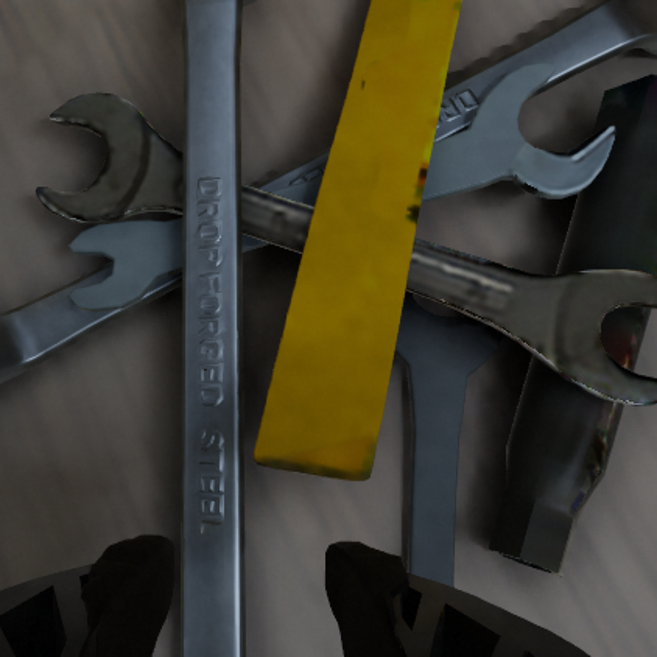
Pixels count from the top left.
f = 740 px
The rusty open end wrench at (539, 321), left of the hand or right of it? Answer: Right
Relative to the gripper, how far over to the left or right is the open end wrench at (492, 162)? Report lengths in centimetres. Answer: Right: 6.1 cm
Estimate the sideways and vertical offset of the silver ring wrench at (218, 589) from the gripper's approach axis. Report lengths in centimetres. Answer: Left: 0.4 cm; down: 2.4 cm
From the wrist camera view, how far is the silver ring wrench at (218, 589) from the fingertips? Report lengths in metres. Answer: ~0.049 m
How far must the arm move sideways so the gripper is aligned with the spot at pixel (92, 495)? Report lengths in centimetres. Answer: Left: 3.5 cm
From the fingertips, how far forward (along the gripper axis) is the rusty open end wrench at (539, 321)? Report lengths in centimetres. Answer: ~5.3 cm
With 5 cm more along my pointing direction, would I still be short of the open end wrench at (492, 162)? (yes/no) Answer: Yes
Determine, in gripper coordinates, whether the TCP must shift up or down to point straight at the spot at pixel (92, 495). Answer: Down
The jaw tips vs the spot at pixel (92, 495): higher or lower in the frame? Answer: Lower
